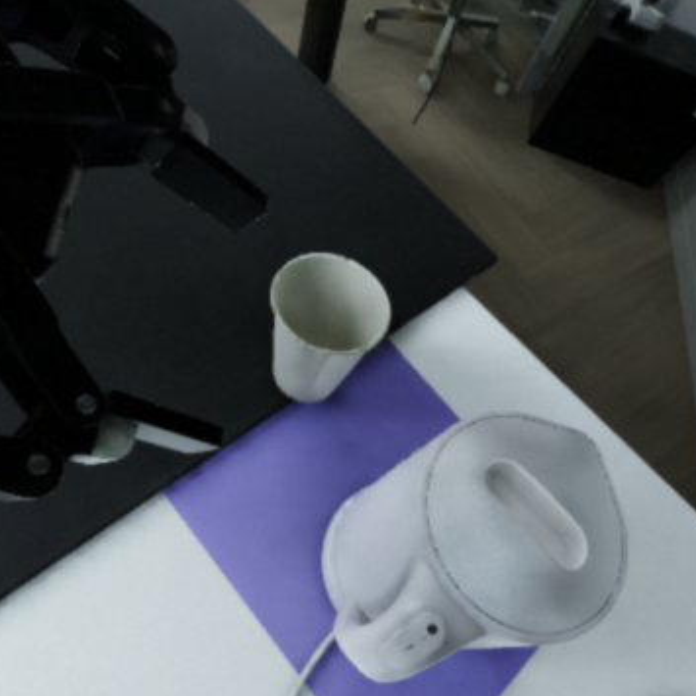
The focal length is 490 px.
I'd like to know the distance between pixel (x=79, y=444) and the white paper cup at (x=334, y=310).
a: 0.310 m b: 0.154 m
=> a
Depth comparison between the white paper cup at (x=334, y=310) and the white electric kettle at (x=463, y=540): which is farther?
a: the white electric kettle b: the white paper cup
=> b
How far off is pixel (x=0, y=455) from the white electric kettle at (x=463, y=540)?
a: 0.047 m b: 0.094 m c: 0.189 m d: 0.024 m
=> c
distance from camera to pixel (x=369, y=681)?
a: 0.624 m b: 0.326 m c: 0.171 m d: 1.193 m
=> b
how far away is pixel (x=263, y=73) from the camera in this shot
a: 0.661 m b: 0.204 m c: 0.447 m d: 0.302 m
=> a
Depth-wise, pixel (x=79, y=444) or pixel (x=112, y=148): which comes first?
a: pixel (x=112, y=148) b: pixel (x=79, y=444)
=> b
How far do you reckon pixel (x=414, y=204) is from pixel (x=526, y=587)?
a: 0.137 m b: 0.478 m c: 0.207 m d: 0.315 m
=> b
